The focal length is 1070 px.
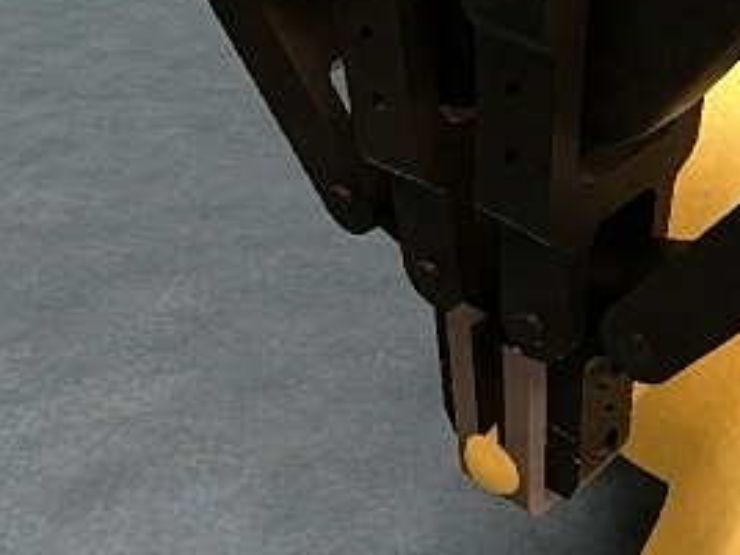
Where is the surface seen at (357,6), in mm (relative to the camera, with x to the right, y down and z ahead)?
(-1, -34, 137)

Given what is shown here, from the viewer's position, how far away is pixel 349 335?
0.310 m

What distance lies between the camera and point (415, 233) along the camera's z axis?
0.525 ft

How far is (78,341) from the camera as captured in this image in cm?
32.1

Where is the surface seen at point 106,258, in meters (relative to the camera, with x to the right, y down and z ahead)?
(-0.077, -0.006, 0.353)

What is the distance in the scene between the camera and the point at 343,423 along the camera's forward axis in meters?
0.281

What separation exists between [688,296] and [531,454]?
53 millimetres

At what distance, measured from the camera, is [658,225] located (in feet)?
0.494

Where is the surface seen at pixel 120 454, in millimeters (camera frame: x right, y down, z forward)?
(-58, 43, 282)

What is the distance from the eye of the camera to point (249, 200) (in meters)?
0.374

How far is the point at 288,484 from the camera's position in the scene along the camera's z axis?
26.6 centimetres

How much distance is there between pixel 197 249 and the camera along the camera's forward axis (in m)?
0.352

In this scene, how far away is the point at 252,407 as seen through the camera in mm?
290
